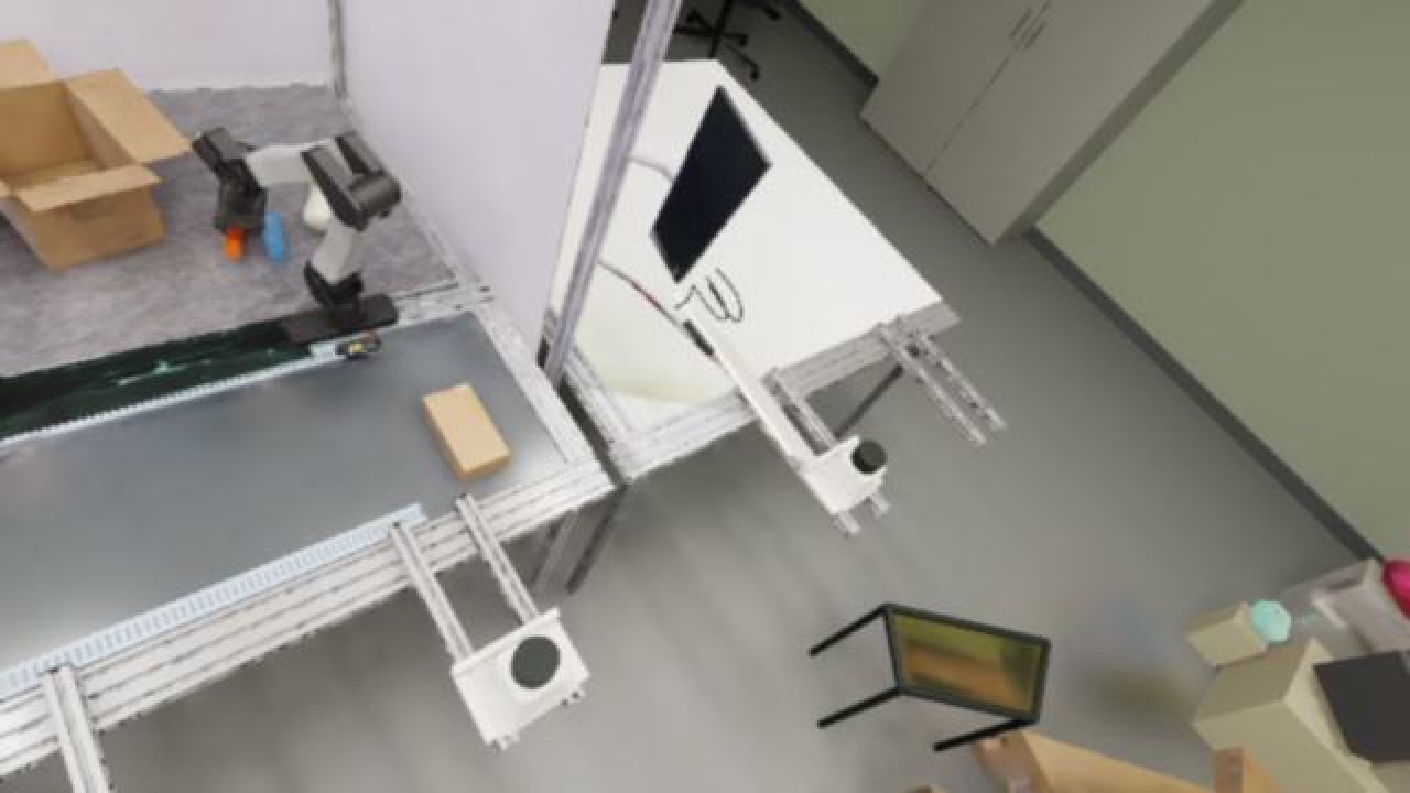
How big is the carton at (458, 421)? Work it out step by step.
True size ≈ 18.9 cm
Opposite edges: (441, 390), (488, 472)
Apparent size = √((488 - 441)² + (472 - 390)²) = 95 px
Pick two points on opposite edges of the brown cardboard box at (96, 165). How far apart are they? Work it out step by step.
True size ≈ 35.6 cm
Opposite edges: (96, 70), (96, 259)
Apparent size = 259 - 70 = 189 px
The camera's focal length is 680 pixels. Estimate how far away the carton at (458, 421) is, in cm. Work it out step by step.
Depth = focal length · true size / apparent size = 680 · 18.9 / 95 = 135.3 cm
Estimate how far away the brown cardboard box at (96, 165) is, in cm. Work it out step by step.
Depth = focal length · true size / apparent size = 680 · 35.6 / 189 = 128.1 cm
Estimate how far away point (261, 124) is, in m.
1.587
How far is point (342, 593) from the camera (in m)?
1.089
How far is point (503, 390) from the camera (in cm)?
141.1
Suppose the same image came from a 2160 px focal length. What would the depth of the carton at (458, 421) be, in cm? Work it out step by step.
Depth = focal length · true size / apparent size = 2160 · 18.9 / 95 = 429.7 cm
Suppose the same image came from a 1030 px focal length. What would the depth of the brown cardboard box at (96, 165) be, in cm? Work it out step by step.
Depth = focal length · true size / apparent size = 1030 · 35.6 / 189 = 194.0 cm
